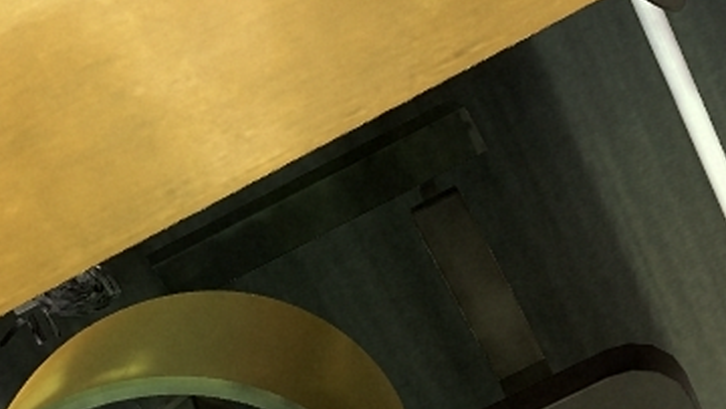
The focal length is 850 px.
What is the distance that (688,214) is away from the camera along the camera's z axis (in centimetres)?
116.7

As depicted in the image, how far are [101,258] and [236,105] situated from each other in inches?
2.33

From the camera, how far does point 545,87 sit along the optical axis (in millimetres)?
1109

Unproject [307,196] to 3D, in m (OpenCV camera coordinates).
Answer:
(-0.065, -0.010, 1.035)

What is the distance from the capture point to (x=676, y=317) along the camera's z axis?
1.211 m

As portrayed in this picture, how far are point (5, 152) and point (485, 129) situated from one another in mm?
924

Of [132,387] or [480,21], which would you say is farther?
[480,21]

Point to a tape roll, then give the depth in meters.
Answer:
(132,353), 0.144 meters

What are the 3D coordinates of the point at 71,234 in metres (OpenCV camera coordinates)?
(-0.081, 0.009, 0.246)

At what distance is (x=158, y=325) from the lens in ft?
0.493

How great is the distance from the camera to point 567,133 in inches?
44.39

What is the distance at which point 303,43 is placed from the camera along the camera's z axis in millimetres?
233

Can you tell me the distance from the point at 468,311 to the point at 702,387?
1.418ft

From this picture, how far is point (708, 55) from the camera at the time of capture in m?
1.105

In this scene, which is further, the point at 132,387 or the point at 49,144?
the point at 49,144

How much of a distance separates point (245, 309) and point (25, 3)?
0.121 m

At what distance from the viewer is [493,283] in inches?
42.35
